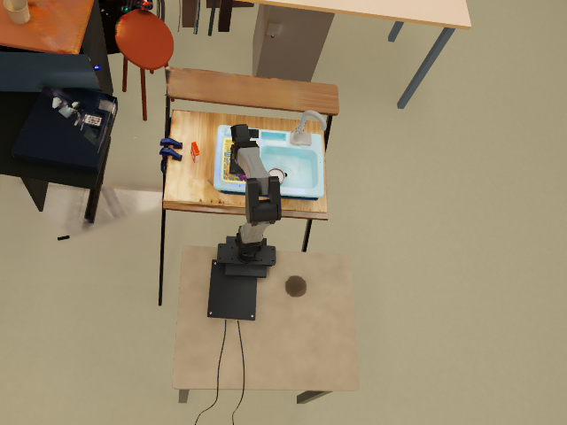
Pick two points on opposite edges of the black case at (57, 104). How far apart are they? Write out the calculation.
Actual size ≈ 39.5 cm
Edge pixels: (56, 166), (59, 54)
Size in the image = sqrt((59 - 56)^2 + (166 - 54)^2) = 112 px
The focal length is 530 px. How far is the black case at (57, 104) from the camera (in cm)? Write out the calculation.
Distance from the camera = focal length * actual size / size in the image = 530 * 39.5 / 112 = 186.9 cm
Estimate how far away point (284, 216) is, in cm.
192.6
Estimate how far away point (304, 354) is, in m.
1.740
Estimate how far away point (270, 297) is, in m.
1.800
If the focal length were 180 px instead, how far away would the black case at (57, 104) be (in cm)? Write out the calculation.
Distance from the camera = focal length * actual size / size in the image = 180 * 39.5 / 112 = 63.5 cm
